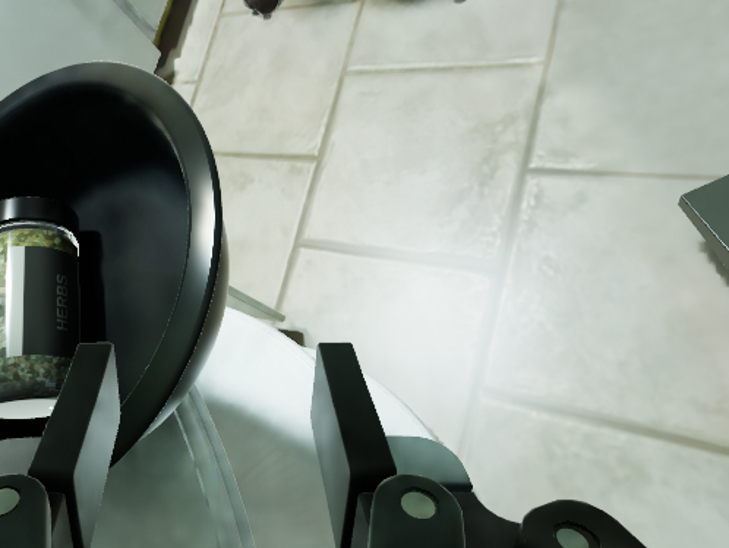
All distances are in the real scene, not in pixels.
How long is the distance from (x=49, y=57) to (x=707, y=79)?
0.910 m

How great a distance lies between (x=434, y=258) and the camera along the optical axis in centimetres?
86.0

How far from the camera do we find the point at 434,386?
0.809m

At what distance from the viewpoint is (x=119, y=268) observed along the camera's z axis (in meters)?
0.246

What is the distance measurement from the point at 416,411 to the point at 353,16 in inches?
26.51

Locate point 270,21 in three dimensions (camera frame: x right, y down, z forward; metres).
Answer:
(-0.190, -0.482, 1.082)

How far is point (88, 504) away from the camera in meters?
0.088

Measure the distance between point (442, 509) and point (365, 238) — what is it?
2.692 feet

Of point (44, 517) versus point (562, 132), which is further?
point (562, 132)

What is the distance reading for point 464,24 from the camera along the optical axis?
3.134 ft

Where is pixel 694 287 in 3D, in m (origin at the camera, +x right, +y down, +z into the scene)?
(0.353, 0.016, 0.768)

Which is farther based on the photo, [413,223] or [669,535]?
[413,223]

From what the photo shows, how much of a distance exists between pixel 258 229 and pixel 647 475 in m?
0.608

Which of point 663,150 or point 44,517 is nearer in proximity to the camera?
point 44,517

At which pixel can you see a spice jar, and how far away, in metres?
(16, 311), 0.204 metres

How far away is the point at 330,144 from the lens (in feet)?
3.163

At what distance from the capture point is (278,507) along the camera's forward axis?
46.6 cm

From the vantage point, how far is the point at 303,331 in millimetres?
881
